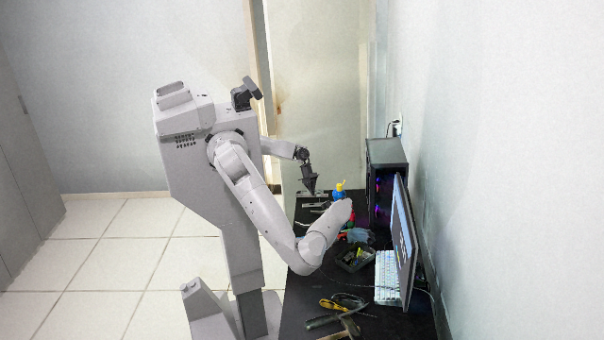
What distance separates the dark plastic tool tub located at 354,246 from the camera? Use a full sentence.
From where the picture was taken, the dark plastic tool tub located at 354,246 is about 2.13 metres away.
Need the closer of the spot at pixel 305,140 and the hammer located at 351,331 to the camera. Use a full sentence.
Of the spot at pixel 305,140 and the hammer located at 351,331, nearest the camera position is the hammer located at 351,331.
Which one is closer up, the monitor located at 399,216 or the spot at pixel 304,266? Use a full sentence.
Comparing the monitor located at 399,216 with the spot at pixel 304,266, the nearer to the camera is the spot at pixel 304,266.
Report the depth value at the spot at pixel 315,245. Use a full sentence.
The camera is separated from the spot at pixel 315,245 by 1.62 metres.
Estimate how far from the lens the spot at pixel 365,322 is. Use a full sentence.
The z-distance from the camera to the spot at pixel 365,322 is 1.78 metres.
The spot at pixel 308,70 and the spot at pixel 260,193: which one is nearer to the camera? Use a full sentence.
The nearer to the camera, of the spot at pixel 308,70 and the spot at pixel 260,193, is the spot at pixel 260,193.
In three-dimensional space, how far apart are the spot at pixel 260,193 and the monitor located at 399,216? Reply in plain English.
Straight-line distance, the spot at pixel 260,193 to the monitor located at 399,216: 0.58 metres.
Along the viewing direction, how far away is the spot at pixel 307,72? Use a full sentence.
Measured from the camera, the spot at pixel 307,72 is 3.04 metres away.
